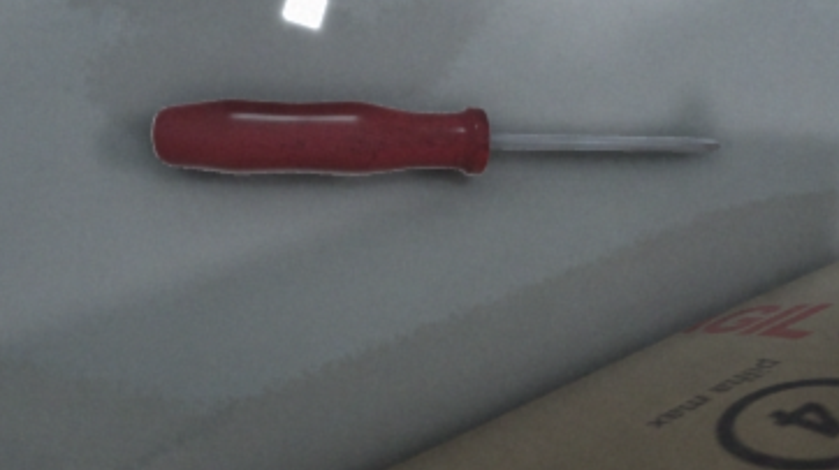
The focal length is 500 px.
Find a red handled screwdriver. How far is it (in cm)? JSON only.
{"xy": [460, 135], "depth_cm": 16.0}
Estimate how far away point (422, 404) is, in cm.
16.3
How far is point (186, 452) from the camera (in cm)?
14.4
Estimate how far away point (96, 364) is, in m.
0.142
